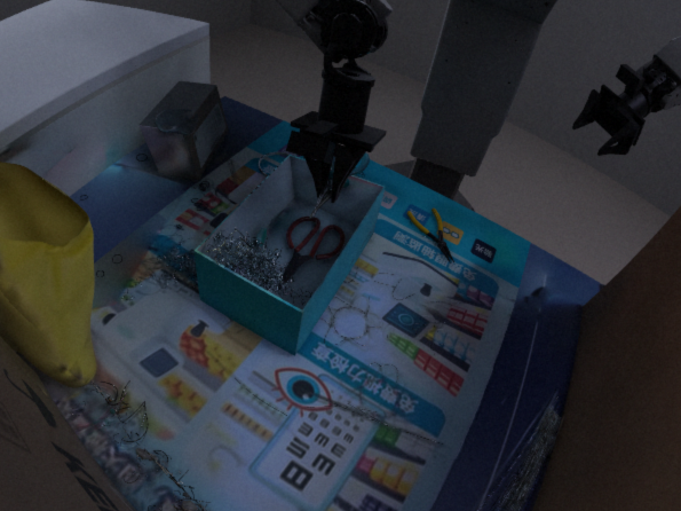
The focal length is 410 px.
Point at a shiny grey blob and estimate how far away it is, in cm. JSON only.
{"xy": [187, 125], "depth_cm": 68.9}
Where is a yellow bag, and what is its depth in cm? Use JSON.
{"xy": [1, 221], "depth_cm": 51.3}
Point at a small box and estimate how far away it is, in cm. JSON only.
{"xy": [202, 144], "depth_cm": 76.2}
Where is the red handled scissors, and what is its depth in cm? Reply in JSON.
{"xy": [292, 268], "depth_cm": 62.6}
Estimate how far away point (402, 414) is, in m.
0.49
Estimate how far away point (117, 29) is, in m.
0.81
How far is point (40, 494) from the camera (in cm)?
17.9
